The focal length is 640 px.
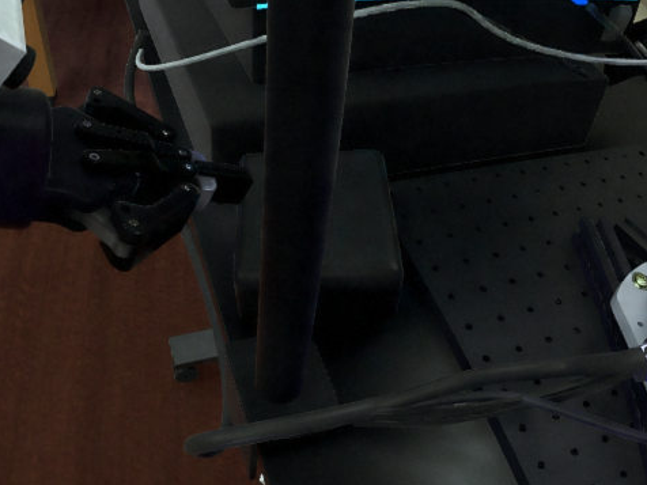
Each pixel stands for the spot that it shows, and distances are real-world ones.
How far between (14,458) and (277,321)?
41.68 inches

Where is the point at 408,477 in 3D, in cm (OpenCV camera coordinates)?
(5.1, 13.0, 34.3)

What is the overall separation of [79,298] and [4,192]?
47.53 inches

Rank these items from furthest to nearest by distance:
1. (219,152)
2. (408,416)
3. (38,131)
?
(219,152) > (408,416) > (38,131)

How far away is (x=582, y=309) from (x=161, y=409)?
0.985 meters

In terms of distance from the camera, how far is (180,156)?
34.4 centimetres

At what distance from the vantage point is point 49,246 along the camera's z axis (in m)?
1.487

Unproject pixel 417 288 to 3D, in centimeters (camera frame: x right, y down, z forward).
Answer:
(6.5, 3.1, 44.0)

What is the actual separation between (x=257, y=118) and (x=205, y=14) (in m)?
0.162

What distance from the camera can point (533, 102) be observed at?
0.514 metres

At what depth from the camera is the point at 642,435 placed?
0.979 ft

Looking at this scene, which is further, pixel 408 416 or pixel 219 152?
pixel 219 152

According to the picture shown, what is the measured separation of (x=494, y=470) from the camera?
0.350 metres

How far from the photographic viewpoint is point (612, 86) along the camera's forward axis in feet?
1.947

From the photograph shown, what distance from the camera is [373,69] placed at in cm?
47.8

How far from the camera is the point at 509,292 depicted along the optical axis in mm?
430

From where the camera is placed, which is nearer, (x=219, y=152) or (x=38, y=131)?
(x=38, y=131)

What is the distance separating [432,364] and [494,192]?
169mm

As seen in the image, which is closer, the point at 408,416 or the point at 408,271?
the point at 408,416

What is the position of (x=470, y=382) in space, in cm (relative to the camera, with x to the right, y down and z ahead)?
(8.3, 7.5, 34.6)

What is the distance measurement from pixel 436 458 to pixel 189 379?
978 millimetres

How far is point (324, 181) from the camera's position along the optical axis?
24.0 cm

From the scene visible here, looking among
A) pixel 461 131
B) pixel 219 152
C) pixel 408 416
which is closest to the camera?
pixel 408 416
